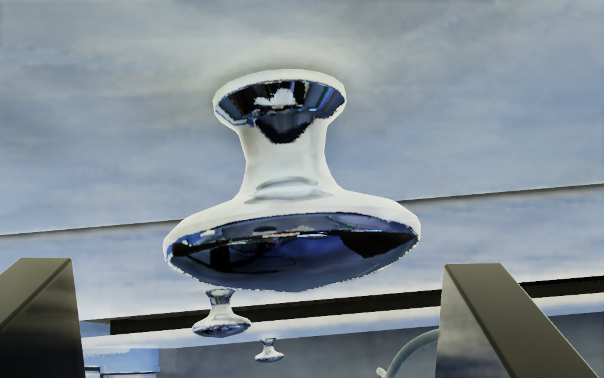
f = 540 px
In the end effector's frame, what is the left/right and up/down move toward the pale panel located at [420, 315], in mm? It's 99 mm to the right and 175 mm down in the gripper's frame.
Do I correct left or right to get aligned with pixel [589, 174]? I'm going with right.
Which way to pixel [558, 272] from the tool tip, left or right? Right, I think.
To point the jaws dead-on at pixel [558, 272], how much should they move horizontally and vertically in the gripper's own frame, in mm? The alignment correction needed for pixel [558, 272] in the gripper's frame is 180 mm to the right and 117 mm down.
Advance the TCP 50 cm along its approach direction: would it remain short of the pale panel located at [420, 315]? Nope.
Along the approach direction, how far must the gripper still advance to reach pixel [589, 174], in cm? Roughly 6.0 cm.
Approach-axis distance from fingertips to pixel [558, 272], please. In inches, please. Roughly 10.7 in ahead of the tips.
